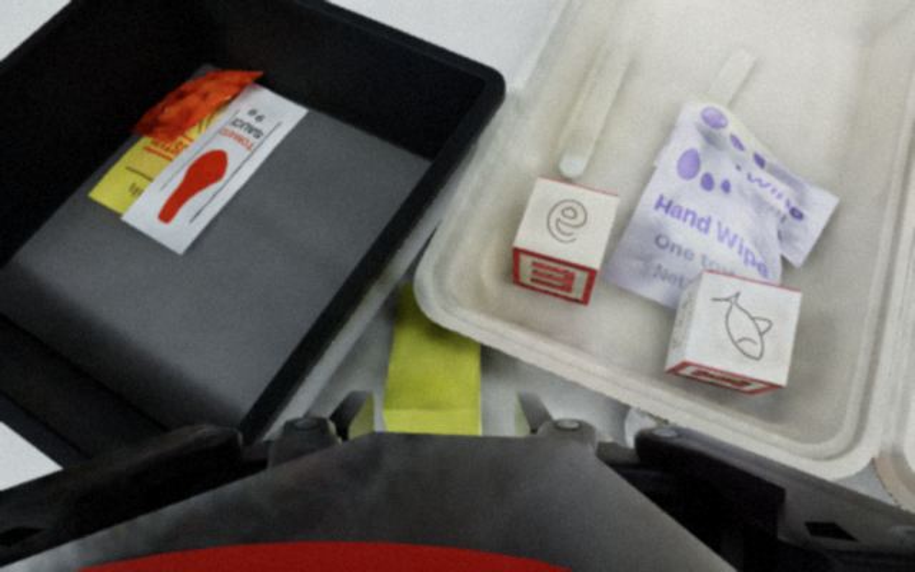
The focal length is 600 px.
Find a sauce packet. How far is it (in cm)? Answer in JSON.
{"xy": [235, 162], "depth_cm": 25.4}
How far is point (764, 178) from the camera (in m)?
0.222
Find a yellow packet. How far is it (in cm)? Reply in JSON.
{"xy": [143, 158], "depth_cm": 25.8}
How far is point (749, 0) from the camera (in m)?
0.274
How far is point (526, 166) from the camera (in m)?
0.230
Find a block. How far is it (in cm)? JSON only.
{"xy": [568, 269], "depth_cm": 19.9}
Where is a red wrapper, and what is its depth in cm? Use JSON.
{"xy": [169, 123], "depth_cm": 26.2}
